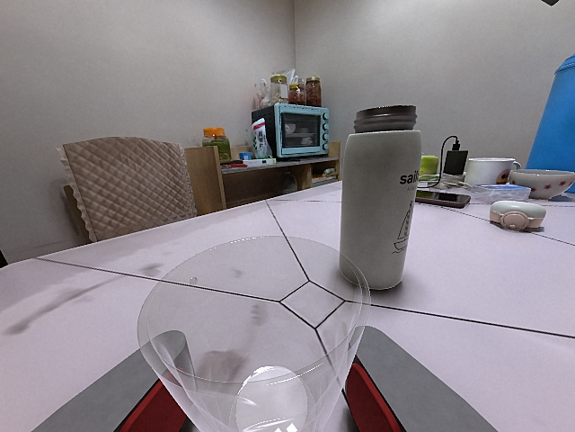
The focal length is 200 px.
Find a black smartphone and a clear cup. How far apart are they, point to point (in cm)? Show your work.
Black smartphone: pixel (455, 203), depth ≈ 42.0 cm
Clear cup: pixel (296, 309), depth ≈ 12.4 cm
Offset across the image ≈ 35.2 cm
Depth offset = 42.0 - 12.4 = 29.6 cm
Total distance = √(offset across the image² + depth offset²) = √(35.2² + 29.6²) = 46.0 cm
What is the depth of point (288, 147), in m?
1.182
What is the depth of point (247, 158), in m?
1.250
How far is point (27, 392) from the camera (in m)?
0.127
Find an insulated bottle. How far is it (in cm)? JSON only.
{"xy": [381, 199], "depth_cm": 16.9}
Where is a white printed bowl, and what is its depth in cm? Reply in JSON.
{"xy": [548, 189], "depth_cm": 43.3}
